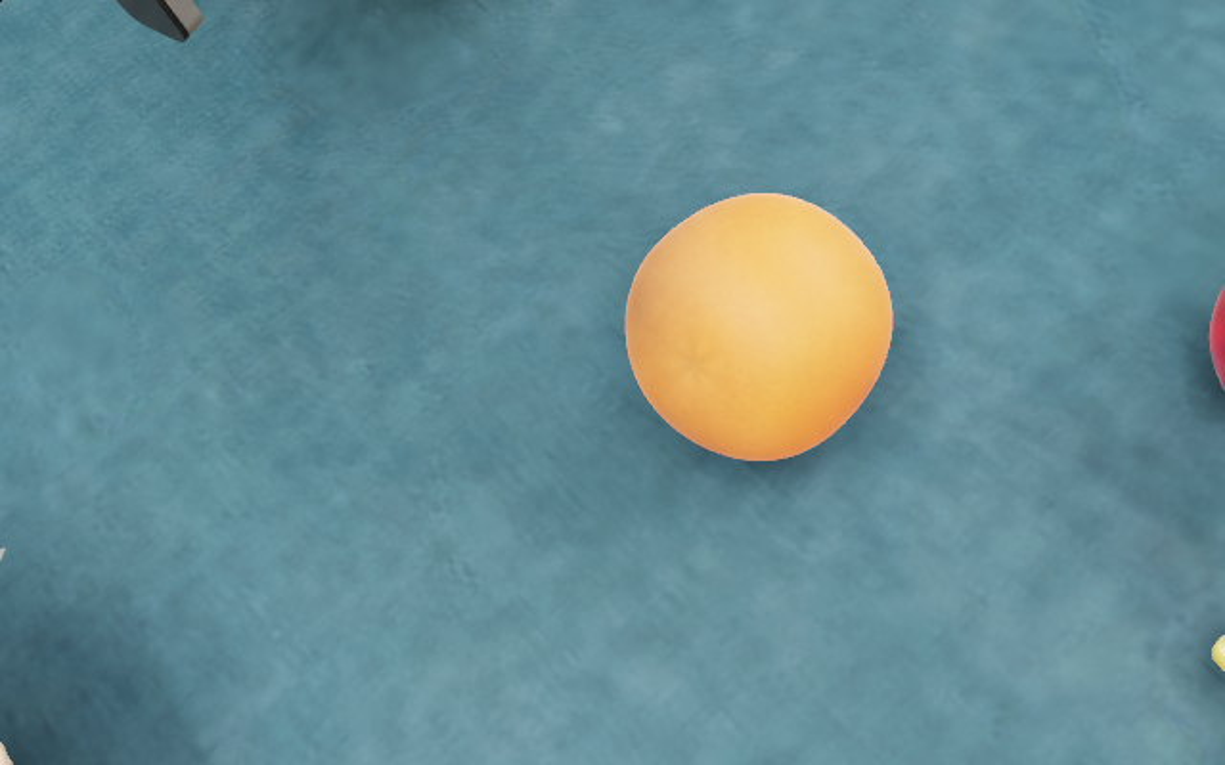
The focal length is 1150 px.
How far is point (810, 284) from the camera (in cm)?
30.6
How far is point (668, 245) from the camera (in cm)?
32.8
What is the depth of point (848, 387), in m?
0.32
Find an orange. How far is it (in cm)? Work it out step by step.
Position in the image: (722, 366)
Opposite edges: (664, 419), (851, 232)
Apparent span = sqrt((851 - 664)**2 + (419 - 232)**2) = 264 px
True span ~ 7.4 cm
Depth = focal length * true span / apparent span = 1150 * 7.4 / 264 = 32.2 cm
